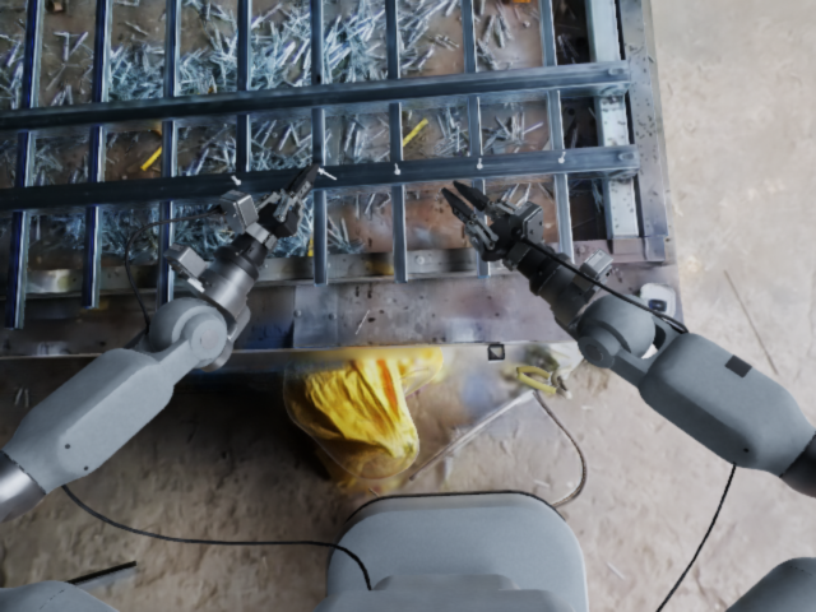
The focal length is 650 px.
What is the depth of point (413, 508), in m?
1.46
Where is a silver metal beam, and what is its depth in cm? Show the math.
Pixel: (616, 190)
Edge pixels: (604, 209), (636, 206)
Span in the image = √((636 - 604)² + (209 - 206)²) = 32 px
Real span ≈ 4.9 cm
Depth = focal length · real span / span in the image = 650 · 4.9 / 32 = 99.5 cm
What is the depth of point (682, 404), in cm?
77.0
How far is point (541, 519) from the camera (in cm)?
141.9
